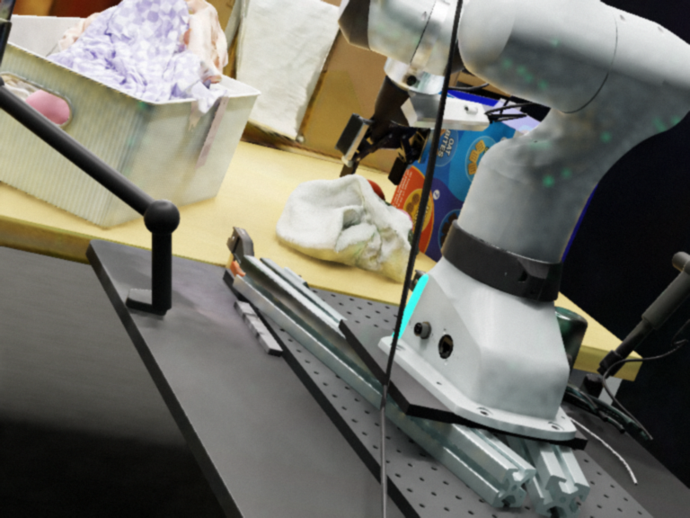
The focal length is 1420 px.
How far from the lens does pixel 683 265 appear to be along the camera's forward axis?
1755 mm

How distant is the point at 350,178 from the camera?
192.5 cm

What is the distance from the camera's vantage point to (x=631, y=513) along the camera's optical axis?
53.89 inches

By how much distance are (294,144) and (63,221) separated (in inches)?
34.85

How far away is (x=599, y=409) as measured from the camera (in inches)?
66.38

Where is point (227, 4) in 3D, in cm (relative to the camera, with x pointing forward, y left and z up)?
(239.4, 19.8, 42.8)

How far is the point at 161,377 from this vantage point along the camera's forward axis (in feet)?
4.298

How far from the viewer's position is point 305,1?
7.803 feet

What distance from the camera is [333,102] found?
2.491 m

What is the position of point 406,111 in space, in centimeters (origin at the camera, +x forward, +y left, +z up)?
(193.2, -8.4, 20.1)

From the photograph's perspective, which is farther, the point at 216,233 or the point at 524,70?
the point at 216,233

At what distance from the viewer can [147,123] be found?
1.643 m

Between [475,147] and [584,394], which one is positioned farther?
[475,147]

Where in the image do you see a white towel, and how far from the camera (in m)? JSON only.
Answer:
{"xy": [351, 210], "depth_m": 1.891}

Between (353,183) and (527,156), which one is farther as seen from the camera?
(353,183)

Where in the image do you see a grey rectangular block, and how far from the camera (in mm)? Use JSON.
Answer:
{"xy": [255, 330], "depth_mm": 1496}

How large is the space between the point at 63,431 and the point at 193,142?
1218 mm

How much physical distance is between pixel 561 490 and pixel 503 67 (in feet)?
1.273

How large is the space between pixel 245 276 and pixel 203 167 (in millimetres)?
342
